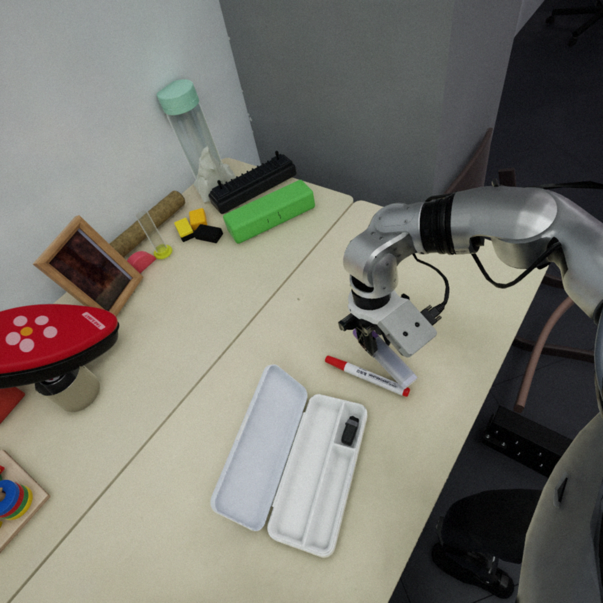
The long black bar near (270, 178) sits 97.0cm from the camera.
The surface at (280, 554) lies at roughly 53.8cm from the camera.
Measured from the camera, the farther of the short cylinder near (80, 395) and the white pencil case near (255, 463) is the short cylinder.
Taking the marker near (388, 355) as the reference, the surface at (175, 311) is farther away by 17.4cm.
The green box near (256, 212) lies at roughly 87.7cm from the camera.
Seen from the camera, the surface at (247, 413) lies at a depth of 56.2cm.
